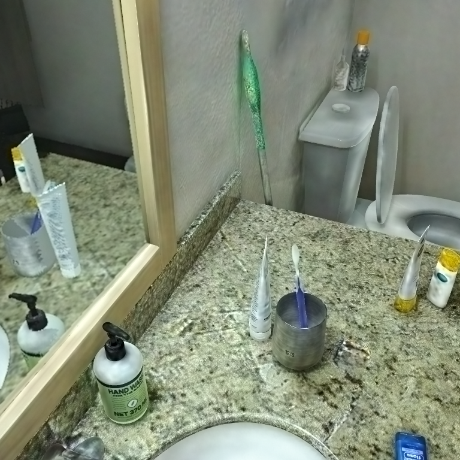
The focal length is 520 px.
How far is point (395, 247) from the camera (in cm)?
109.5
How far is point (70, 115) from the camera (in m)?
0.608
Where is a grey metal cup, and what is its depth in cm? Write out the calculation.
Pixel: (300, 348)
Opposite edges: (273, 327), (325, 333)
Size in pixels = √((325 − 273)² + (333 − 327)²) = 52 px
True size ≈ 8.0 cm
Depth = focal length × true size ÷ size in pixels = 520 × 8.0 ÷ 52 = 80.0 cm
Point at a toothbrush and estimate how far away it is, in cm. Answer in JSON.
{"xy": [295, 257], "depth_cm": 81.3}
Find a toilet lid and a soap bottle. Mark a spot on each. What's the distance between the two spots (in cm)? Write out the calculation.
Toilet lid: pixel (391, 133), depth ≈ 172.0 cm
Soap bottle: pixel (115, 394), depth ≈ 71.8 cm
Offset across the image ≈ 88.5 cm
Depth offset = 172.0 − 71.8 = 100.2 cm
Total distance = √(offset across the image² + depth offset²) = √(88.5² + 100.2²) = 133.7 cm
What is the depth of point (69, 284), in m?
0.690
